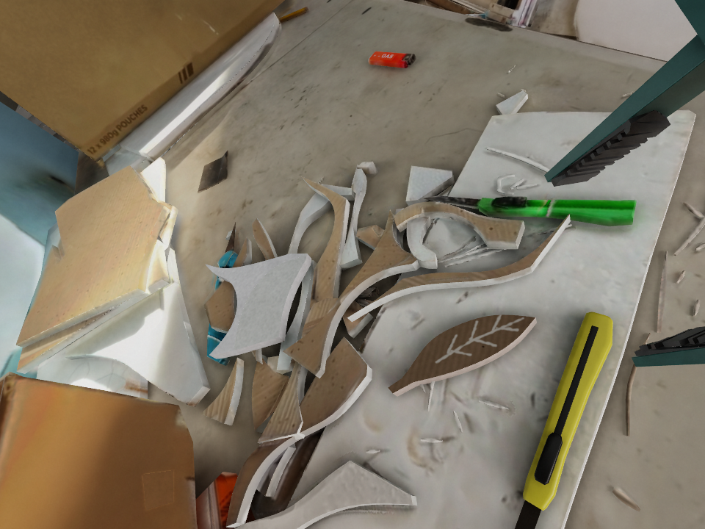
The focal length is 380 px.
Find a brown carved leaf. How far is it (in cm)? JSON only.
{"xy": [454, 349], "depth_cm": 27.2}
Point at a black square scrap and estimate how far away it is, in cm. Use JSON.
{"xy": [211, 173], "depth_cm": 63.5}
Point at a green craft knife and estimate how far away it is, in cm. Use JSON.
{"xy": [598, 207], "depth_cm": 28.1}
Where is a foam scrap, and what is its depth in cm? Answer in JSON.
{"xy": [395, 257], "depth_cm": 33.8}
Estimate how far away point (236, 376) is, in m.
0.364
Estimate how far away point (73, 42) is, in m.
0.704
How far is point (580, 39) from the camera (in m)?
1.529
